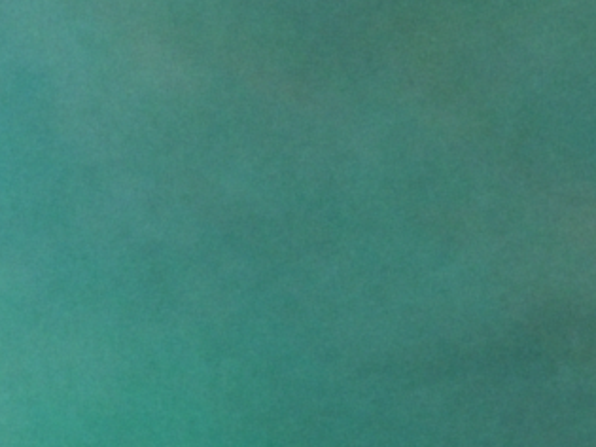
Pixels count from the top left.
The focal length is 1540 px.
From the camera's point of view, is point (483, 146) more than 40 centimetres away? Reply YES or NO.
NO
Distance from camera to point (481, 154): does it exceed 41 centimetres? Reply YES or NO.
NO
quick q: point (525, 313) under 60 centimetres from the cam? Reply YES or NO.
YES
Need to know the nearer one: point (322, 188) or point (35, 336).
point (322, 188)
